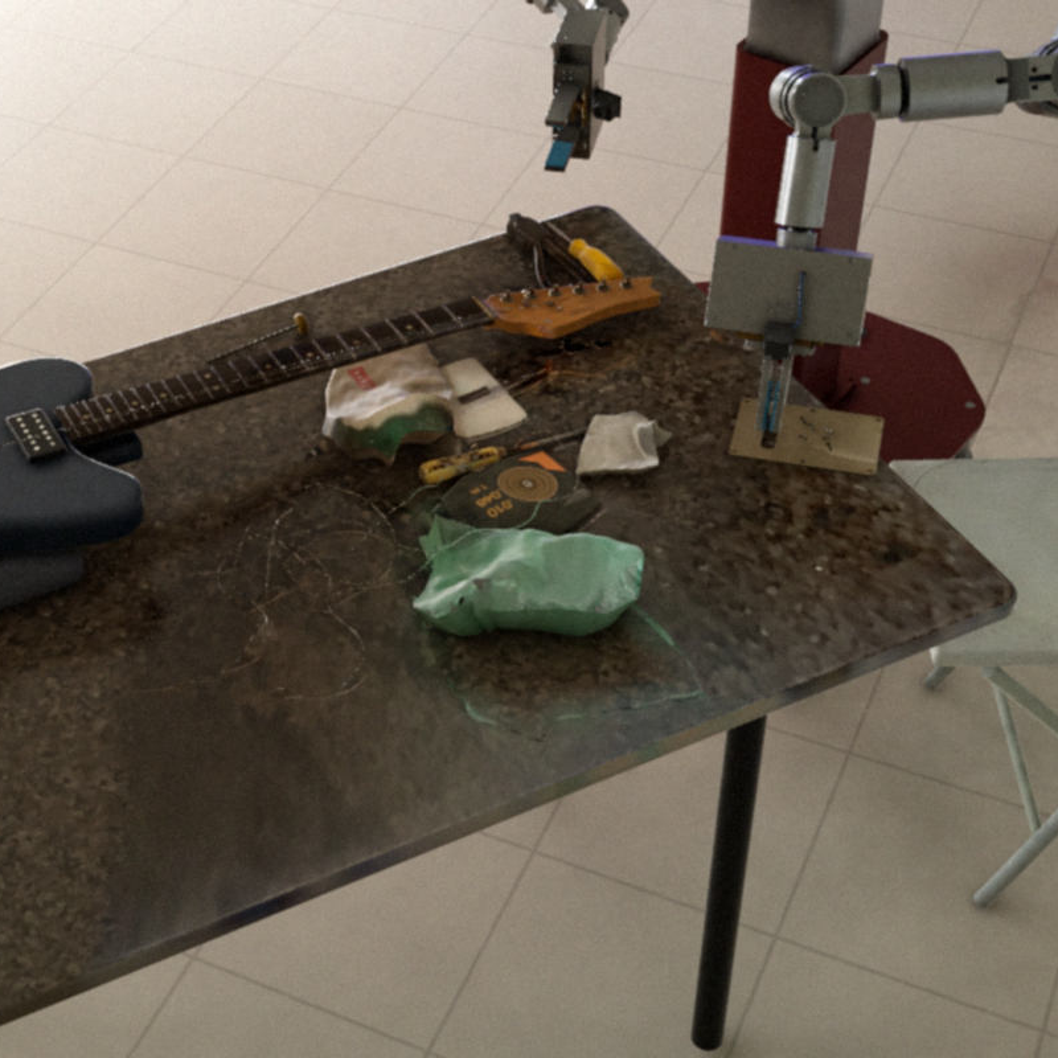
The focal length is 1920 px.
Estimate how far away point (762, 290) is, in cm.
179.9
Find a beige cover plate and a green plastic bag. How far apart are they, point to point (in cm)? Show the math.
Beige cover plate: pixel (845, 455), depth ≈ 184.1 cm
Green plastic bag: pixel (487, 578), depth ≈ 165.2 cm
Gap in the image plane ≈ 37.5 cm
Depth gap = 184.1 − 165.2 = 18.9 cm
Distance = √(gap in the image plane² + depth gap²) = √(37.5² + 18.9²) = 42.0 cm
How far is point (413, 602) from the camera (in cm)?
173.0
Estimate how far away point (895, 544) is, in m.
1.751
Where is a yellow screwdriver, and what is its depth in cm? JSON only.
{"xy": [435, 474], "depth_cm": 183.5}
